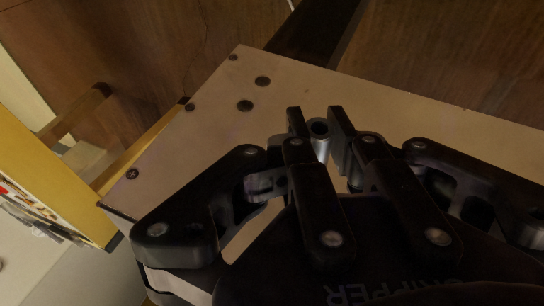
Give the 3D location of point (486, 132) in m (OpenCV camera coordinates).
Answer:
(0.251, -0.024, 0.377)

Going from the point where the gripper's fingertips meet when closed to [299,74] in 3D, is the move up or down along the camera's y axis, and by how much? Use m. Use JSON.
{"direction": "up", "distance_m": 0.090}

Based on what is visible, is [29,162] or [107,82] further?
[107,82]

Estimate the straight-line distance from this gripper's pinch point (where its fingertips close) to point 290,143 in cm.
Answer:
5.1

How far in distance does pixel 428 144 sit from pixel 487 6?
0.899 meters

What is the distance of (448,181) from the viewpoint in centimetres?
12.4

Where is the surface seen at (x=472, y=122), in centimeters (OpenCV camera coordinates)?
(24.0, -3.6, 38.6)

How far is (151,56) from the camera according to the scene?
1.514 m

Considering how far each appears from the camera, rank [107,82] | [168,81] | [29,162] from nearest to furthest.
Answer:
[29,162] → [168,81] → [107,82]

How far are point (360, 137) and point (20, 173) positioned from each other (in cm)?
128.1

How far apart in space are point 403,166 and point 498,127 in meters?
0.360

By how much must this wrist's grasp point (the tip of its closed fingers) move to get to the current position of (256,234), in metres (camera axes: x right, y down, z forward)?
(-0.037, 0.092, 0.125)

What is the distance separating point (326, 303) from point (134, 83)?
1.886 meters

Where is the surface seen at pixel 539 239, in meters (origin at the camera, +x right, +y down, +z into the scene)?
(0.073, 0.023, 0.087)

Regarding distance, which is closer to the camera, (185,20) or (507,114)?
(507,114)

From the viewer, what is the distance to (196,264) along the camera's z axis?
8.5cm

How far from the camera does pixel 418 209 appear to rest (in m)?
0.086

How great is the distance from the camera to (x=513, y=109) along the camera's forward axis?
96.3cm

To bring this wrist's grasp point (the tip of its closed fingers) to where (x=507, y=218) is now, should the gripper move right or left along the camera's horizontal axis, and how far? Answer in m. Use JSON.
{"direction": "right", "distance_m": 0.047}

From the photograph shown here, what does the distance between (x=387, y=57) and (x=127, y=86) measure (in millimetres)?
1425

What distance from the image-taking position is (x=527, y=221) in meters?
0.088

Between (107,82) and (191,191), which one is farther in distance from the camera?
(107,82)

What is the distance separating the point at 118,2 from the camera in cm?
134.2

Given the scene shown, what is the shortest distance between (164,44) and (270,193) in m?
1.455

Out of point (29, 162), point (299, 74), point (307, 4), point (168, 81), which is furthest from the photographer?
point (168, 81)

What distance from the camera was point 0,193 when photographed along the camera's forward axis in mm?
1454

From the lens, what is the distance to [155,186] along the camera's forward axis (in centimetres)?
32.8
